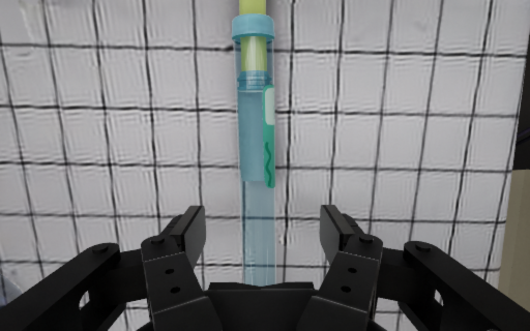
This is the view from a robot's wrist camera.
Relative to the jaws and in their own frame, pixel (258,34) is 0.3 cm to the left, 10.9 cm up and 6.8 cm forward.
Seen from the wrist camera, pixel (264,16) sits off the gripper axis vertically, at 12.2 cm up.
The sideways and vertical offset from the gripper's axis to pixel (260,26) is 0.2 cm to the left and 11.4 cm up.
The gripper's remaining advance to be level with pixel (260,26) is 6.9 cm.
